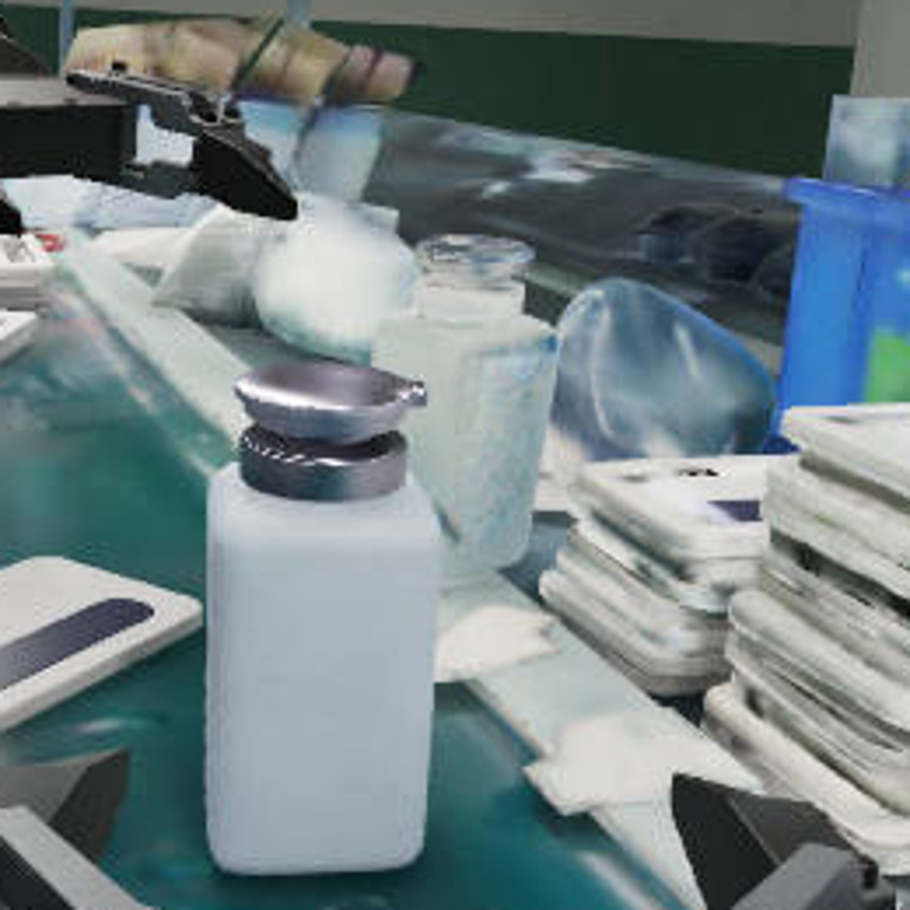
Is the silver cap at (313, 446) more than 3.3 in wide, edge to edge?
no
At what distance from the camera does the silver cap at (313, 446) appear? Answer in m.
0.310 m
